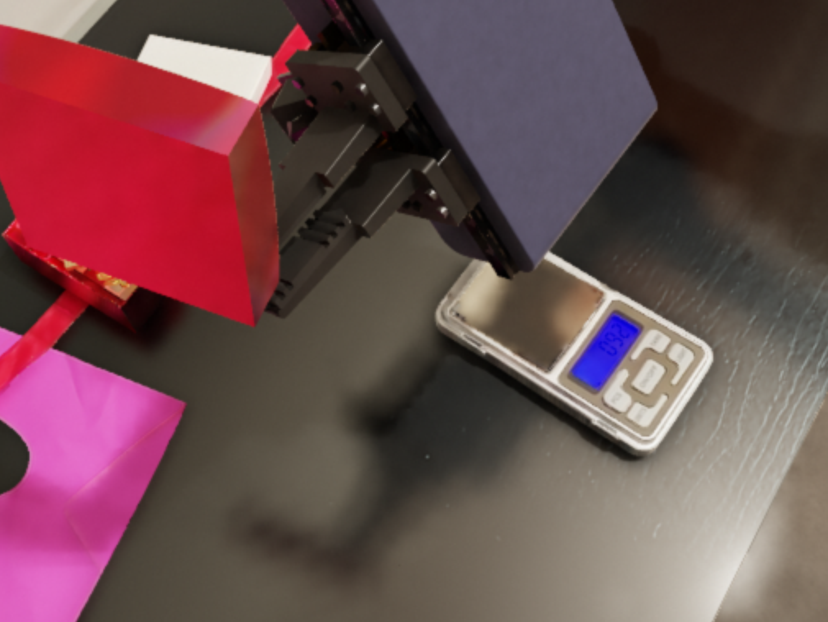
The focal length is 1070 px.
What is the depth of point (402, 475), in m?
0.485
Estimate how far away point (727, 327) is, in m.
0.506
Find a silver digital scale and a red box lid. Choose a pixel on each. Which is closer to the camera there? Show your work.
Silver digital scale: pixel (633, 393), depth ≈ 47.7 cm
Red box lid: pixel (77, 110), depth ≈ 26.7 cm
Comparison: 26.7 < 47.7
Answer: red box lid
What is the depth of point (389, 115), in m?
0.325
